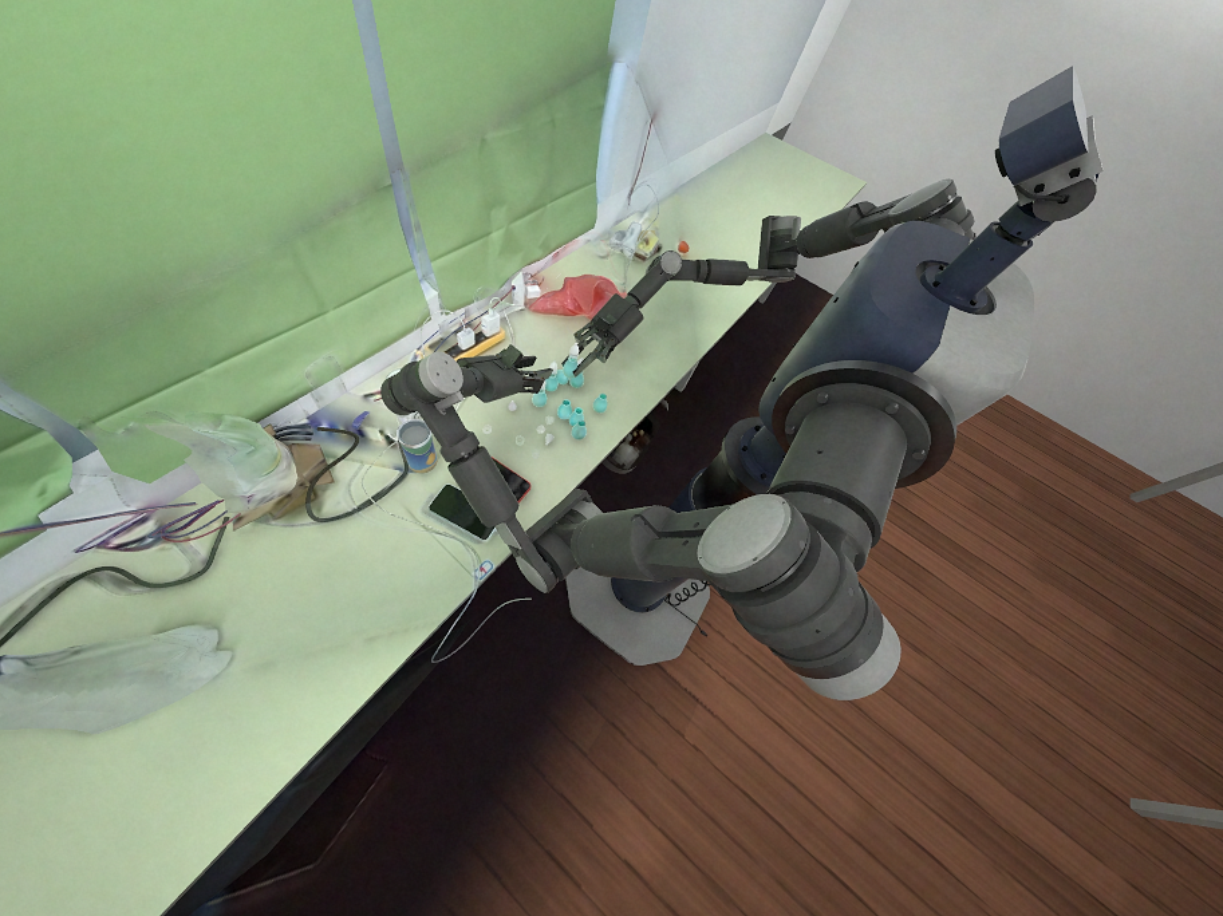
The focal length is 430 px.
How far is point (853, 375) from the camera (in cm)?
44.2
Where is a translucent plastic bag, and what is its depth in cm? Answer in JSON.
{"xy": [54, 699], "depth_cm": 61.5}
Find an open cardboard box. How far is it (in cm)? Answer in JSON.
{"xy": [306, 470], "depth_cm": 86.3}
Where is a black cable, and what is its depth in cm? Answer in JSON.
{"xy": [82, 575], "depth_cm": 74.0}
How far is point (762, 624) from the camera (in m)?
0.350
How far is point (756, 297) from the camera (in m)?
1.461
